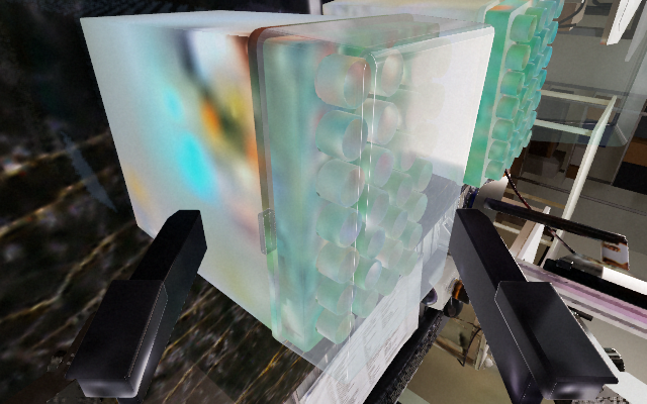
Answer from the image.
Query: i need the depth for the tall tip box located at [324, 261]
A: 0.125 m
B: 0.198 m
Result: A
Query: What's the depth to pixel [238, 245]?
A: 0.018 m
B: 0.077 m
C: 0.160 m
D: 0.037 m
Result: C
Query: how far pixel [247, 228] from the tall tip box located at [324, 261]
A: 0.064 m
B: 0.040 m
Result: B
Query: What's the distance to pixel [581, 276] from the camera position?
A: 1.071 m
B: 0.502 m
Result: B
